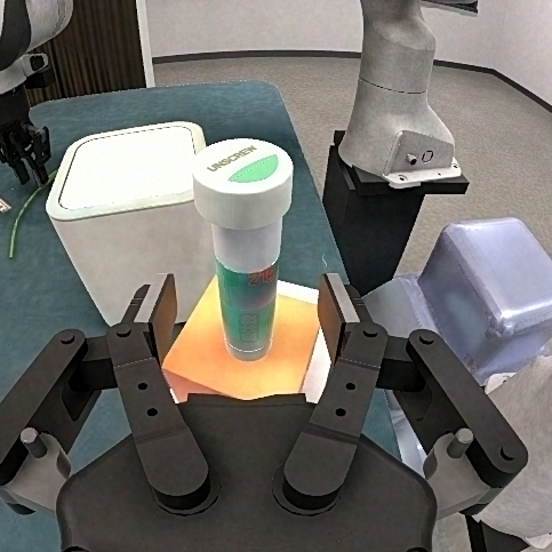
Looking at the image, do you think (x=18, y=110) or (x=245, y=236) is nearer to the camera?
(x=245, y=236)

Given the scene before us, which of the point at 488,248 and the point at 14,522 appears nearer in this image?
the point at 14,522

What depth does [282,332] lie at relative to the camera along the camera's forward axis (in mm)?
190

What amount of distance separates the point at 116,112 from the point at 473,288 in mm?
796

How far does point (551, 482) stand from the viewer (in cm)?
16.2

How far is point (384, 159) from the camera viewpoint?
0.50 meters

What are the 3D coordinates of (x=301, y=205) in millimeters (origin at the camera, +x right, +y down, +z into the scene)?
(36, -100, 500)

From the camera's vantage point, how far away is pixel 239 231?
0.358 ft

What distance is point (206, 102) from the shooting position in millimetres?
738

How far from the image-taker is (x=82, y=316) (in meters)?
0.36

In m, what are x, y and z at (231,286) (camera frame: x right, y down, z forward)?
(-0.017, 0.004, 0.132)

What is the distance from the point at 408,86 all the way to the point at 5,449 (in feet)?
1.75

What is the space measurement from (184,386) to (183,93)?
805 mm

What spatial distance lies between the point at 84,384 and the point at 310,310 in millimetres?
128

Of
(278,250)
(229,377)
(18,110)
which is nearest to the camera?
(278,250)

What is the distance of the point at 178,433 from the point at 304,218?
431 millimetres

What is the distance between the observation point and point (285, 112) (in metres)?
0.71

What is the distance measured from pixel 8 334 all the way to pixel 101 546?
388 millimetres

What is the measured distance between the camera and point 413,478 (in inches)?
2.67

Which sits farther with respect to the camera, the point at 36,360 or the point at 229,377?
the point at 229,377

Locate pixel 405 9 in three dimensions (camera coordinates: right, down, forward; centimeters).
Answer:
(19.4, -36.5, 38.0)

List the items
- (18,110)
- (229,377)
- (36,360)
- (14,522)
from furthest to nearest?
(18,110), (14,522), (229,377), (36,360)

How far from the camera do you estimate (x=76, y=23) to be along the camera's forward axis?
0.77 meters
